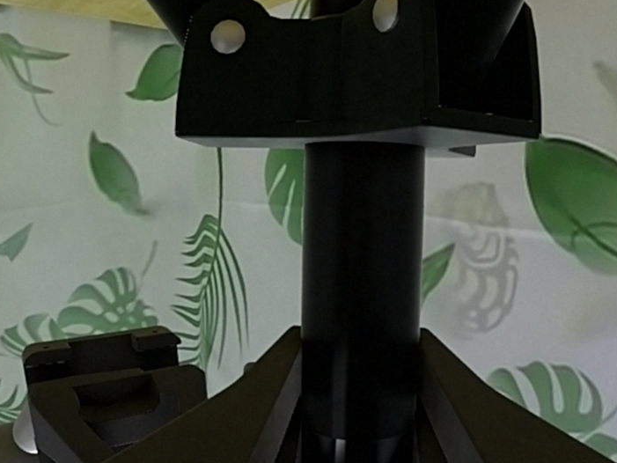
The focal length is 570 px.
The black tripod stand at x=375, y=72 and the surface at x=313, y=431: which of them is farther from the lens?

The surface at x=313, y=431 is the more distant one.

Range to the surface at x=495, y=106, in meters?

About 0.086 m.

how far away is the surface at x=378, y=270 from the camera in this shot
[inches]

About 3.7 in.

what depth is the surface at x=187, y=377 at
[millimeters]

Looks like 202 mm.

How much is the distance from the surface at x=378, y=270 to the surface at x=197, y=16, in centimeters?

Around 5.4 cm, point to point.

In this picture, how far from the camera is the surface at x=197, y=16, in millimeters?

Somewhere near 94 mm.

